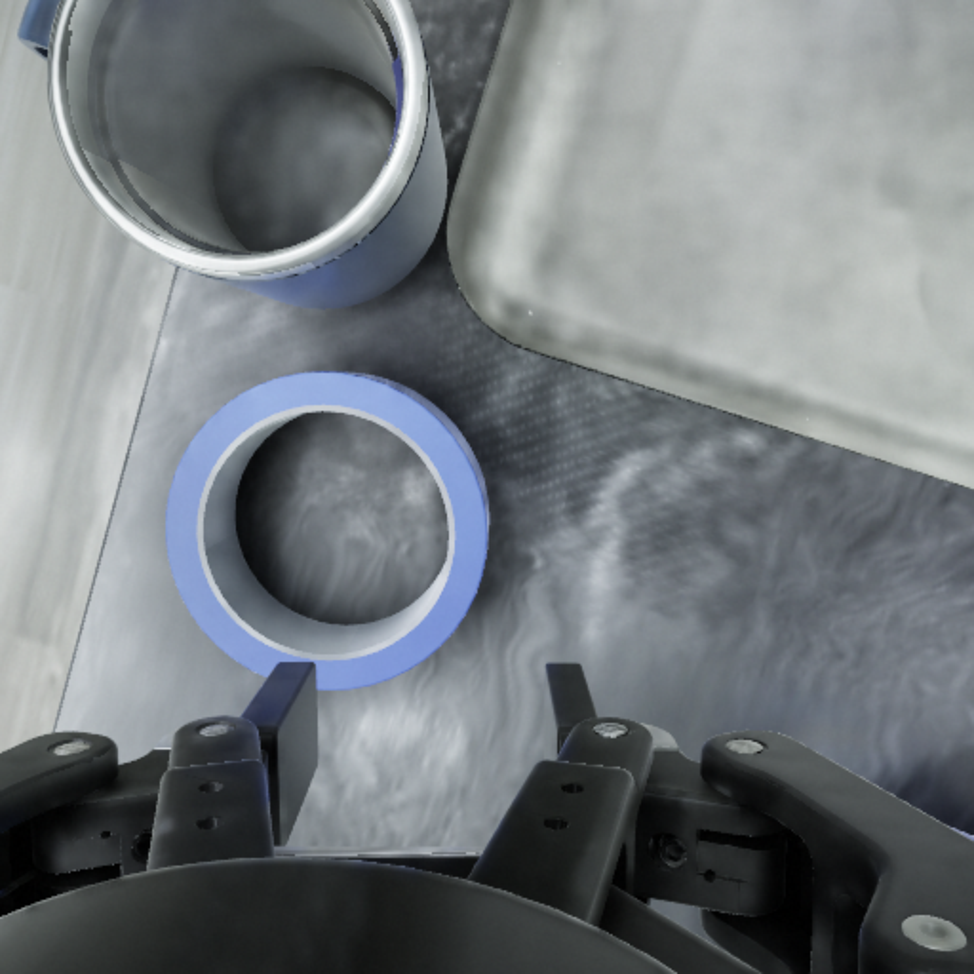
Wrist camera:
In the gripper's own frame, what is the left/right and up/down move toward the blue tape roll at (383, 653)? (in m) left by 0.024 metres, down by 0.024 metres
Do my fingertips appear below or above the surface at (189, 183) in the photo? below
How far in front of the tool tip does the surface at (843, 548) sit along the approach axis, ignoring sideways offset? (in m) 0.157 metres
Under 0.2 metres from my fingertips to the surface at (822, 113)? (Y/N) N
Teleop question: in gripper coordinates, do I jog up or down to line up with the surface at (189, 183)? up
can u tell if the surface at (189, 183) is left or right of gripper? left
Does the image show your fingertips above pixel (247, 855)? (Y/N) Y
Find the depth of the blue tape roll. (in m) 0.306 metres
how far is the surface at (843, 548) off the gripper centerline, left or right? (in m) right by 0.140 metres
